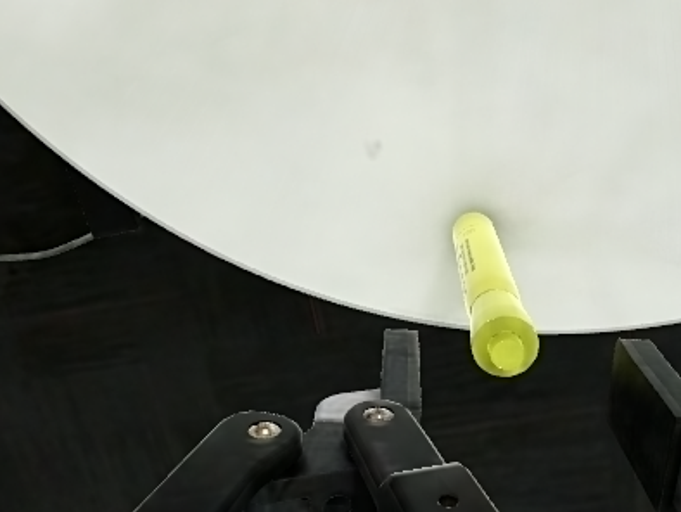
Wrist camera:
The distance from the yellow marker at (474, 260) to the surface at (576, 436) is 96.2 centimeters.
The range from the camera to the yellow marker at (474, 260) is 24.0 centimeters.
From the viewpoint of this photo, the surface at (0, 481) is 122.0 centimeters away.
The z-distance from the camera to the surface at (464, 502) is 9.1 centimeters.
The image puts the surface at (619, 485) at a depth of 111.8 centimeters.
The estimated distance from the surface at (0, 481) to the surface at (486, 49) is 121.2 centimeters.
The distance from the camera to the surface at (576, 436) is 109.9 centimeters.
